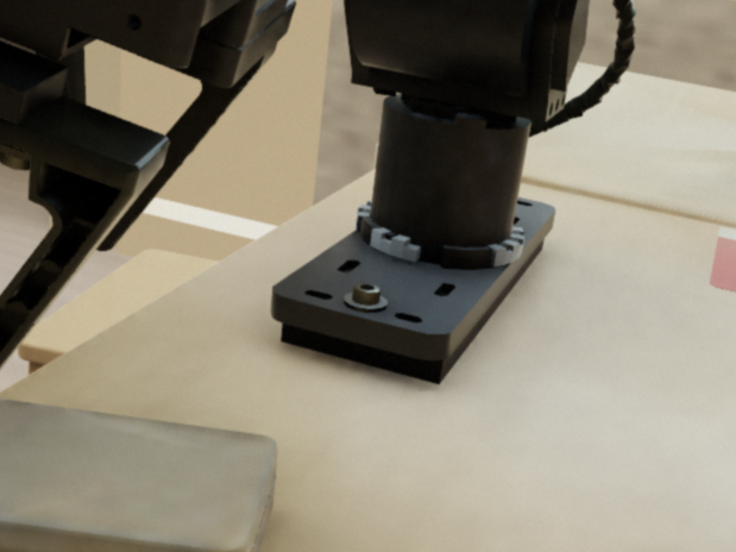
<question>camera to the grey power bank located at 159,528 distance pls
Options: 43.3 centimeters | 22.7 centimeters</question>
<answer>22.7 centimeters</answer>
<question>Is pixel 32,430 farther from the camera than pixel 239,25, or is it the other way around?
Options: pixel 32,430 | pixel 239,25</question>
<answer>pixel 32,430</answer>
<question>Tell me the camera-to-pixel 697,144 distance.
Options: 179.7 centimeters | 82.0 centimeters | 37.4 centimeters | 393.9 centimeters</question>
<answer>82.0 centimeters</answer>
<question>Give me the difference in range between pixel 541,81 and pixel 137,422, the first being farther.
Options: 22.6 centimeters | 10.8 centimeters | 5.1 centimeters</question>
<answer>10.8 centimeters</answer>
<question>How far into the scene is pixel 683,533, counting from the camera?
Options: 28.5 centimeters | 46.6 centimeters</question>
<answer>28.5 centimeters</answer>
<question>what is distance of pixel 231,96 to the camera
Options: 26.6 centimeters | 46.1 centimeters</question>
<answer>26.6 centimeters</answer>
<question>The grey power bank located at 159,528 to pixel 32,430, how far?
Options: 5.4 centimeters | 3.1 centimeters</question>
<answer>5.4 centimeters</answer>
